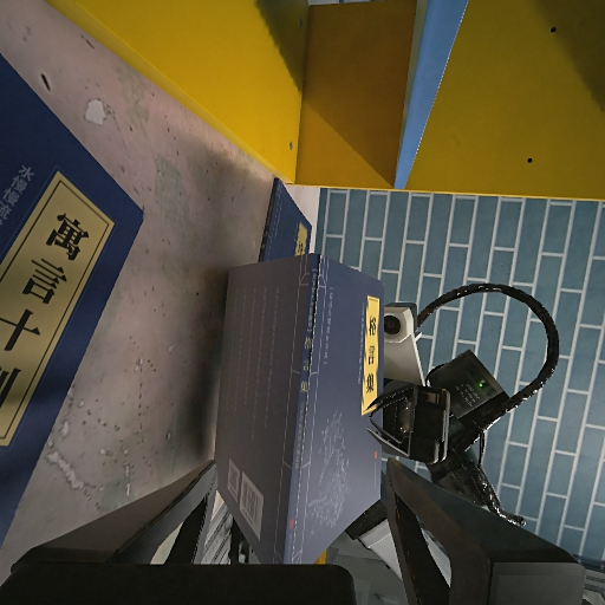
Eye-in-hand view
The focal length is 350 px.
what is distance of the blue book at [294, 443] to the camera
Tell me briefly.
Roughly 190 millimetres from the viewpoint.
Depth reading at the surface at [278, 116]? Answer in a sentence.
It's about 345 millimetres away.
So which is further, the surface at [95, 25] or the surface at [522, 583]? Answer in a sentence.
The surface at [95, 25] is farther.
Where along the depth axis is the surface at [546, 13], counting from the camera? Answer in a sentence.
The depth is 356 millimetres.
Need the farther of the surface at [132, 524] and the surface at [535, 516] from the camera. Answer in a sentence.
It's the surface at [535, 516].
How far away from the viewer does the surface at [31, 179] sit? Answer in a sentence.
The surface at [31, 179] sits about 117 millimetres away.
